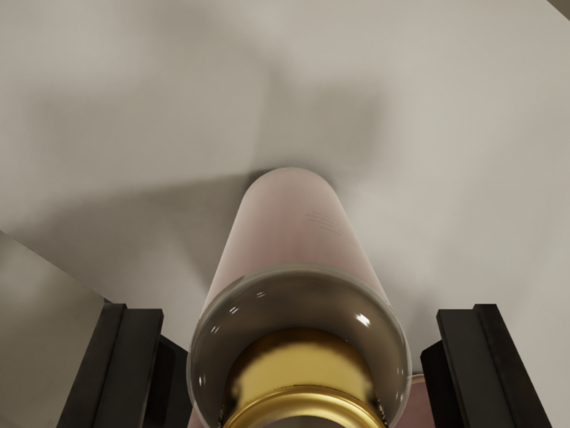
From the viewpoint of this photo, the pink spray bottle @ (340, 328) is 84 millimetres away.
Taking depth into account, the pink spray bottle @ (340, 328) and point (482, 332) are 32 millimetres apart.
Measured from the camera, point (488, 408) is 85 millimetres away.
